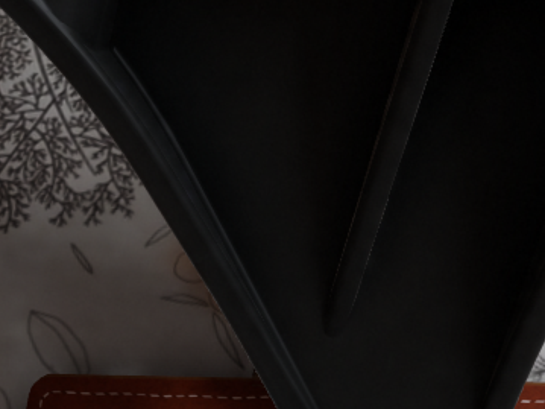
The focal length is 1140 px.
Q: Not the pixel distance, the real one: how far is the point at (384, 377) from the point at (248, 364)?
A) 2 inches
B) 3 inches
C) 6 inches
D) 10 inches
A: B
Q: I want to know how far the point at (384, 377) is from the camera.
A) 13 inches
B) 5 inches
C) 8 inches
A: B
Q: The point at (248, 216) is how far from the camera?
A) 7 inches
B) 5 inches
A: B
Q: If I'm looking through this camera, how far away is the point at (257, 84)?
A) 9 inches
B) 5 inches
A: B
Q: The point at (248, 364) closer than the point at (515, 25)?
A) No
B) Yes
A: A
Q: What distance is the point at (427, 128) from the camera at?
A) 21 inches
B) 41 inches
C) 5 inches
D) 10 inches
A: C
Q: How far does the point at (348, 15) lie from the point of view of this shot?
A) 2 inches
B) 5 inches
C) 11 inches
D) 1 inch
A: B
